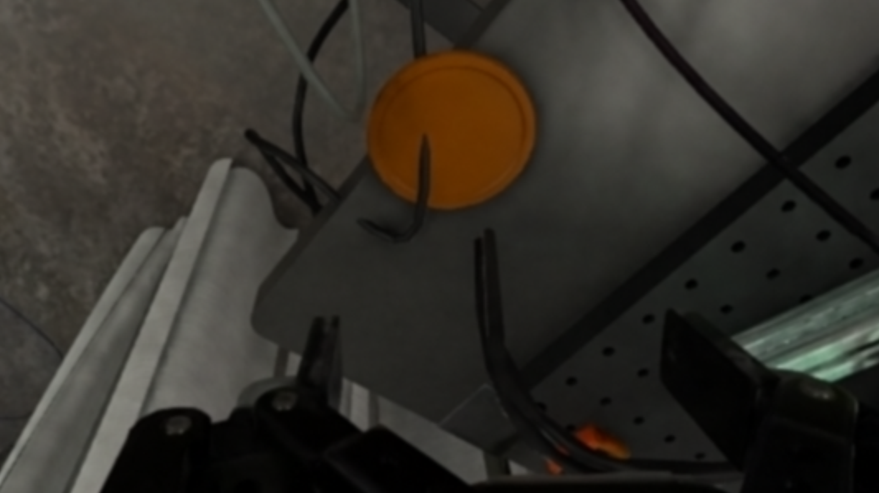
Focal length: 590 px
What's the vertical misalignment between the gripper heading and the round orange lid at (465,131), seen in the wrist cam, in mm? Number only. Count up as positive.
+46

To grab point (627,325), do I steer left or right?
right

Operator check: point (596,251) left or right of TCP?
right

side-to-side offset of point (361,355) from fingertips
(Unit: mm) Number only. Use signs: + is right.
-40

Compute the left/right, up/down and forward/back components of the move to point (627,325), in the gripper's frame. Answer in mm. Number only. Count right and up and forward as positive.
[+87, -49, +103]

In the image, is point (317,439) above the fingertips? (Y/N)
N.

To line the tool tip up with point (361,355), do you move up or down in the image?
down

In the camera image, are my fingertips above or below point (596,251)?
Below.

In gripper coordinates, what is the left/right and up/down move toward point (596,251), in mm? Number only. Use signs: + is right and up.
[+71, -14]

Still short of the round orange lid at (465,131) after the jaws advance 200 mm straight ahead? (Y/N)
N.

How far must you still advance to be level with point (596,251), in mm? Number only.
108

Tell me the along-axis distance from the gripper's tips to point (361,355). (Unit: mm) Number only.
127

